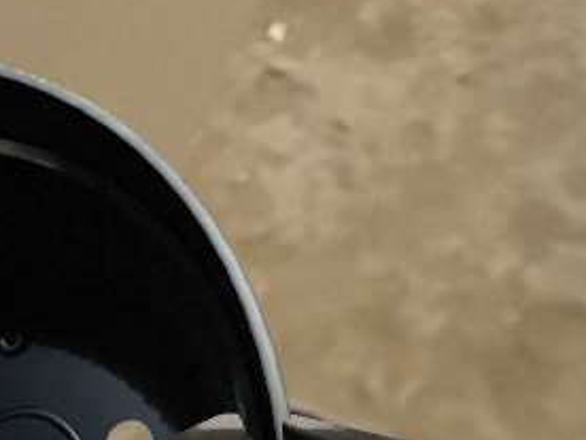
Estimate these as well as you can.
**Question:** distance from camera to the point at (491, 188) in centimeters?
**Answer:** 35.5 cm

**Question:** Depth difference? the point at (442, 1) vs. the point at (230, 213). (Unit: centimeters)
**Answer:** 8.8 cm

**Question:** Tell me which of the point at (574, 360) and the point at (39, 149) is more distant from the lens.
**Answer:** the point at (574, 360)

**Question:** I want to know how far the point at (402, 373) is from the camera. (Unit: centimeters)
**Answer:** 29.8 cm

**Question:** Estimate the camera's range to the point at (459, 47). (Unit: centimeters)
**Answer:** 40.9 cm

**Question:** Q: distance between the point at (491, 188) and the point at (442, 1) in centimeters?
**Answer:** 16.9 cm

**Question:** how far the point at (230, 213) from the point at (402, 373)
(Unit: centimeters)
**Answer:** 14.8 cm

